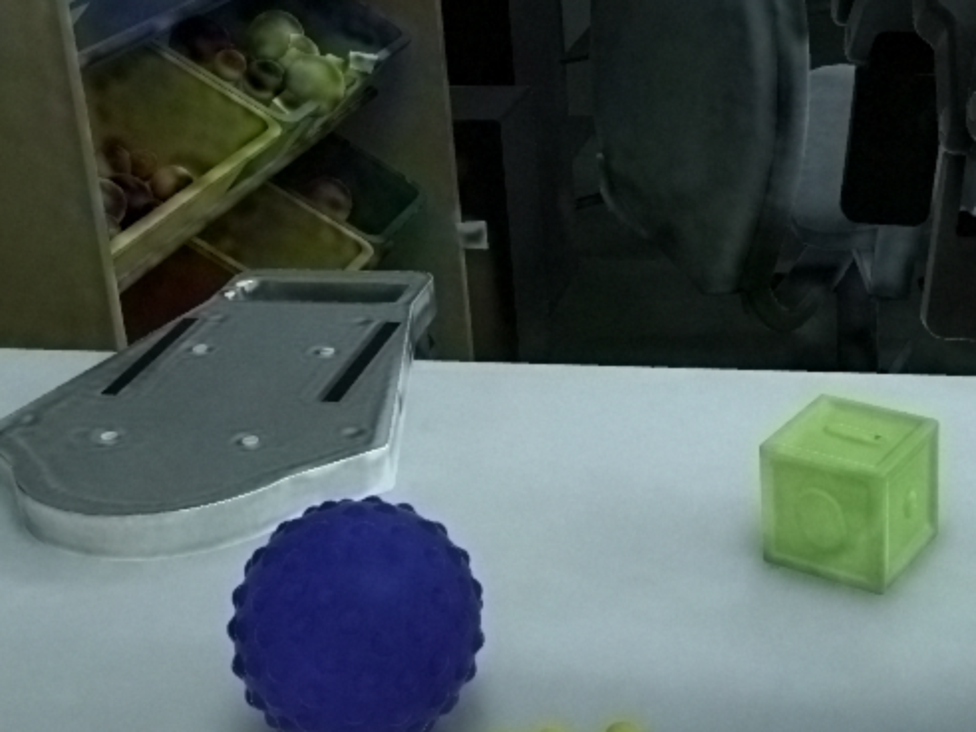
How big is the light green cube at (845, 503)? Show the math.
True size ≈ 7.4 cm
Edges: (828, 580), (868, 403)
Apparent size = sqrt((868 - 828)^2 + (580 - 403)^2) = 181 px
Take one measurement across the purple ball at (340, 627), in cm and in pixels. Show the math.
True size ≈ 8.2 cm
Edges: (227, 632), (480, 621)
Apparent size = sqrt((480 - 227)^2 + (632 - 621)^2) = 253 px
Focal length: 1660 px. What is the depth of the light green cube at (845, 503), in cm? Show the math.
Depth = focal length * true size / apparent size = 1660 * 7.4 / 181 = 67.9 cm
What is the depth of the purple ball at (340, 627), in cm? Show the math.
Depth = focal length * true size / apparent size = 1660 * 8.2 / 253 = 53.8 cm
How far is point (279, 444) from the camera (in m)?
0.742
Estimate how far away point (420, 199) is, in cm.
208.8
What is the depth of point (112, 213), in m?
1.423
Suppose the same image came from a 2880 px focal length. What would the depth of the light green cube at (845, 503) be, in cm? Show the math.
Depth = focal length * true size / apparent size = 2880 * 7.4 / 181 = 117.7 cm
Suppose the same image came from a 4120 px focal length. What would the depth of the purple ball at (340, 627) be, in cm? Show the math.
Depth = focal length * true size / apparent size = 4120 * 8.2 / 253 = 133.5 cm
